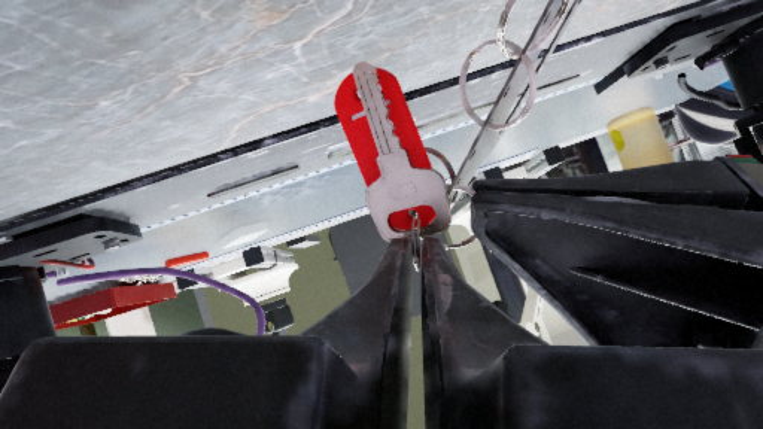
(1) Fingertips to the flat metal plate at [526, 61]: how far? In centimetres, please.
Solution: 5.3 cm
